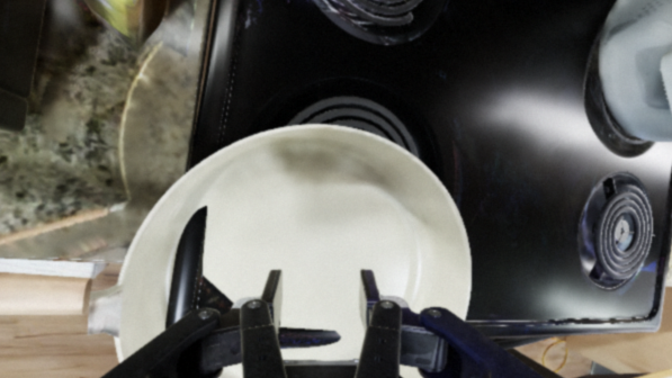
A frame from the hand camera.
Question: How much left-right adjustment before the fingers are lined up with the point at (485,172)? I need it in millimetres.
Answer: 199 mm right

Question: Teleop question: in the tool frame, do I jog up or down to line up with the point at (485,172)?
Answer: up

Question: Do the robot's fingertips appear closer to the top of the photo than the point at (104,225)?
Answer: no

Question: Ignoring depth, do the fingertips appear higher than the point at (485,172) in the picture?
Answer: no

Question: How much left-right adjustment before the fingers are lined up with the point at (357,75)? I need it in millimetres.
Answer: 35 mm right

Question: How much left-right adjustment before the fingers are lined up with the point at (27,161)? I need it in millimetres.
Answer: 265 mm left

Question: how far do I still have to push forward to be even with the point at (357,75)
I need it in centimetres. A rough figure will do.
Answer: 16 cm

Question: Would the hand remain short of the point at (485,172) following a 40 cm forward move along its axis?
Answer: no

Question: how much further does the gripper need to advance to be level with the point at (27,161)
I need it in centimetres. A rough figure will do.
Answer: 11 cm

